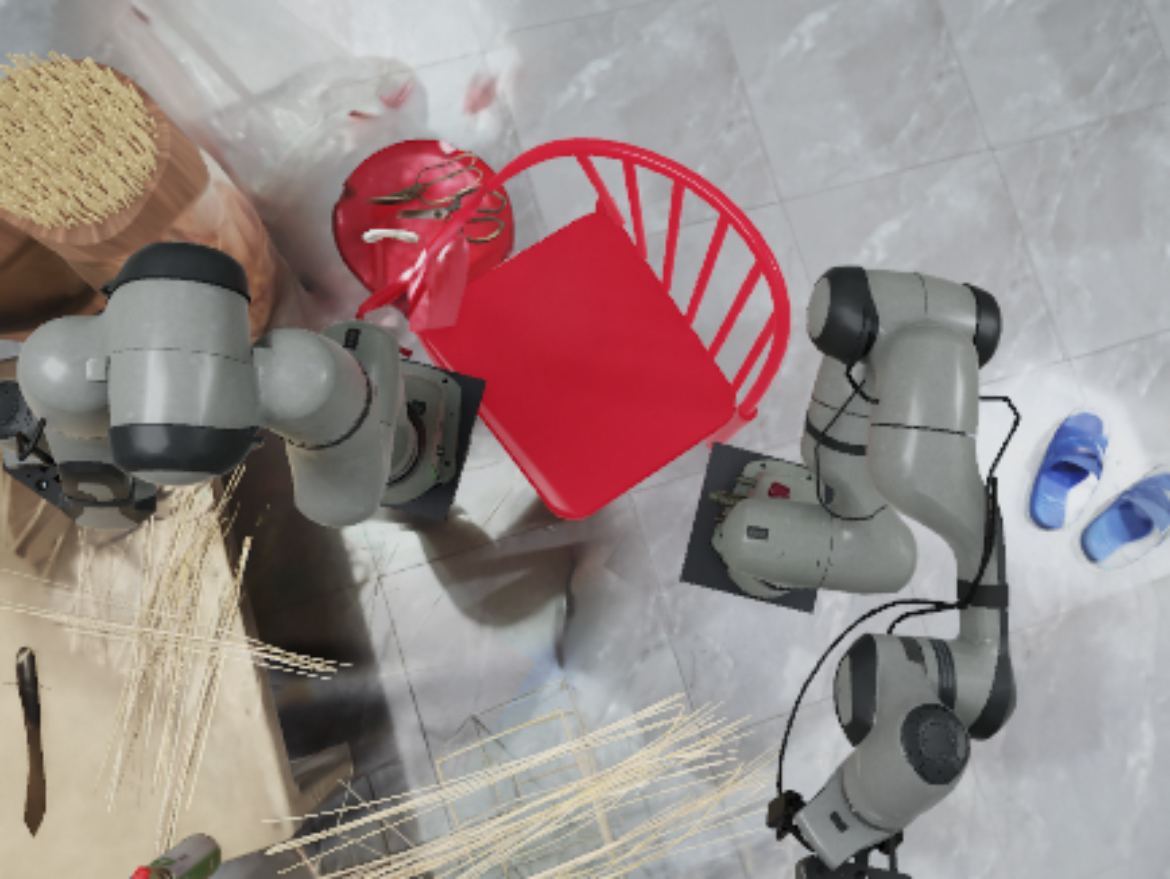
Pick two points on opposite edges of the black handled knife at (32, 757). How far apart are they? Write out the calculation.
Actual span: about 26.3 cm
Endpoints: (26, 647), (37, 832)
Apparent span = sqrt((37 - 26)^2 + (832 - 647)^2) = 185 px
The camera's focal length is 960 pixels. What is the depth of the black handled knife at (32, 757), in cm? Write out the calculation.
Distance from the camera = focal length * actual span / apparent span = 960 * 26.3 / 185 = 136.5 cm
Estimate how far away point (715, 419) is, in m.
1.628
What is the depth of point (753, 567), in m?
1.205
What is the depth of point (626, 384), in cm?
161.4
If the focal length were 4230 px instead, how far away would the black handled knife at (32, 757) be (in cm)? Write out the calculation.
Distance from the camera = focal length * actual span / apparent span = 4230 * 26.3 / 185 = 601.3 cm
